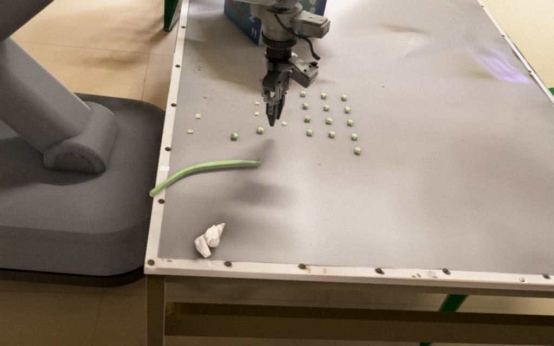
Of the spot at (88, 187) and the crumpled white tissue at (216, 233), the more remote from the camera is the spot at (88, 187).
Of the spot at (423, 11) and the spot at (331, 49), the more remote from the camera is the spot at (423, 11).
Of the spot at (18, 141) and the spot at (465, 332), the more remote from the camera is the spot at (18, 141).
